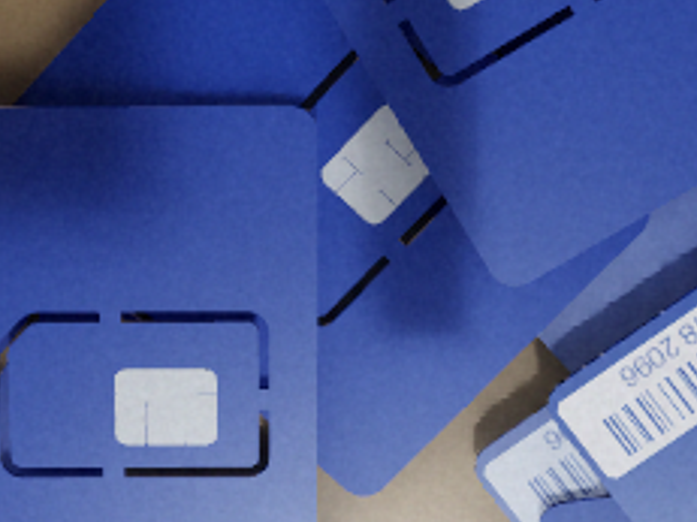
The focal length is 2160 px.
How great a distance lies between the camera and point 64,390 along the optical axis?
22.2 cm

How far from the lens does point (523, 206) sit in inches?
8.63

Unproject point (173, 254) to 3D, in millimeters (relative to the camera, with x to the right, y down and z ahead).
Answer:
(-18, -1, 219)

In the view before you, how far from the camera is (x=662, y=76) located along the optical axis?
21.6 centimetres

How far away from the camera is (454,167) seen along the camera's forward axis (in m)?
0.218

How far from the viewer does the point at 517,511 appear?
23.0 centimetres

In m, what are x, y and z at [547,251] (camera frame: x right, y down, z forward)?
(0.020, -0.001, 0.220)

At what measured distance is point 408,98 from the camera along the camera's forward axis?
0.216m

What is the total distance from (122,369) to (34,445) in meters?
0.012

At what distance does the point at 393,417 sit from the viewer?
22.6 cm

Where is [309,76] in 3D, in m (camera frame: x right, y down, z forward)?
(-0.004, -0.018, 0.217)

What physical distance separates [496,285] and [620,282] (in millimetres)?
13

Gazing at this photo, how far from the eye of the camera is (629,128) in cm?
21.7

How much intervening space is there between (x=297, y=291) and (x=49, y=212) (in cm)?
2.6

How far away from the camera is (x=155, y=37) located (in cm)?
21.6

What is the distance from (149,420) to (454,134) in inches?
1.70

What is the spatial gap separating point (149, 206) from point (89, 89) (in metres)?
0.013

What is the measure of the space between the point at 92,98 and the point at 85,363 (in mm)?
27
